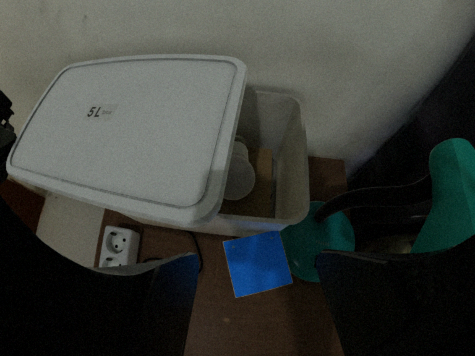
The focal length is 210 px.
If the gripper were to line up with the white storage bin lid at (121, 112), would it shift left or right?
left
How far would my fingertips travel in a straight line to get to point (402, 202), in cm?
15.0
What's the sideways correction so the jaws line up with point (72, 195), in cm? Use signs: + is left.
+13.8
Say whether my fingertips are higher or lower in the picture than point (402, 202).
lower
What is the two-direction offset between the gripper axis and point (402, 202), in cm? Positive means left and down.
-14.1, +1.0
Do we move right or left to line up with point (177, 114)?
left
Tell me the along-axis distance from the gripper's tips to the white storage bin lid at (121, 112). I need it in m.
0.095
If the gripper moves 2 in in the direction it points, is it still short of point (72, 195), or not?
no
